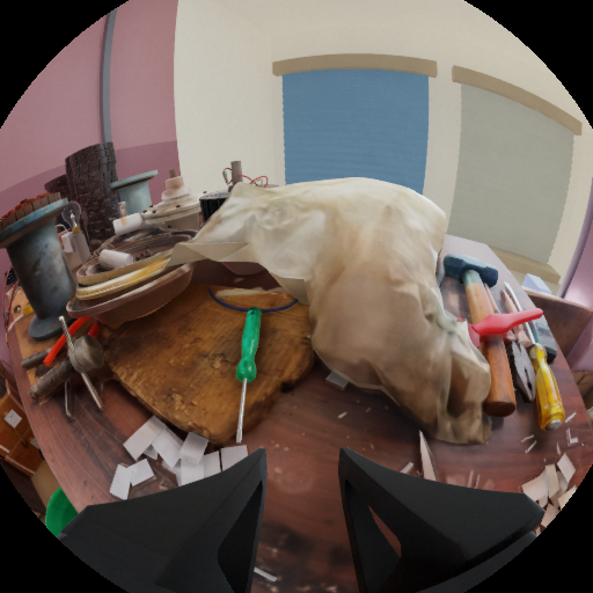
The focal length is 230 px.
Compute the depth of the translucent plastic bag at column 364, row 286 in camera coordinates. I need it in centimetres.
16.5 centimetres
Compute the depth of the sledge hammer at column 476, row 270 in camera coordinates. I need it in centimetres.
28.4 centimetres
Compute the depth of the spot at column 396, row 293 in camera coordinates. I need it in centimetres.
15.1 centimetres
